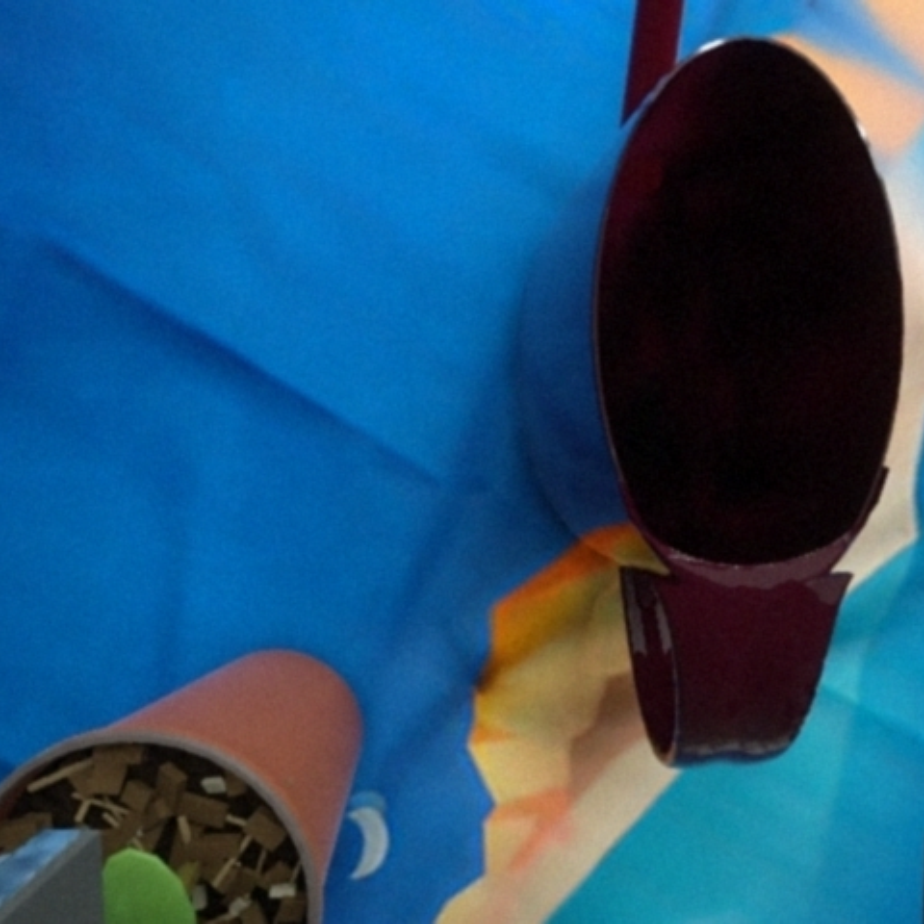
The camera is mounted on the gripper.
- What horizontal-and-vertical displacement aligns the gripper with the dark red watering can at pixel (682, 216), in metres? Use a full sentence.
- In the wrist camera view, aligning the jaws with the dark red watering can takes a move of 0.068 m to the right and 0.152 m up.
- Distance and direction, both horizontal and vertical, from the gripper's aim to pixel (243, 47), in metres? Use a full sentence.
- Centering the claw on pixel (243, 47) means moving it 0.131 m to the left and 0.227 m up.
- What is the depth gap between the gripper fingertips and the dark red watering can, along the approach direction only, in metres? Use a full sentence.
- Depth-wise, along the approach, the dark red watering can lies in front of the fingers by 0.179 m.
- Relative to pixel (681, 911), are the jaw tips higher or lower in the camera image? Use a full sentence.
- In the camera image, the jaw tips appear higher than pixel (681, 911).
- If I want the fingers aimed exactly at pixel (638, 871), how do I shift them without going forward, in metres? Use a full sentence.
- You point straight at pixel (638, 871) after moving 0.052 m to the right and 0.168 m down.
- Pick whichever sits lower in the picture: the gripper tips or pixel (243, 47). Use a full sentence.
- The gripper tips are lower in the picture.
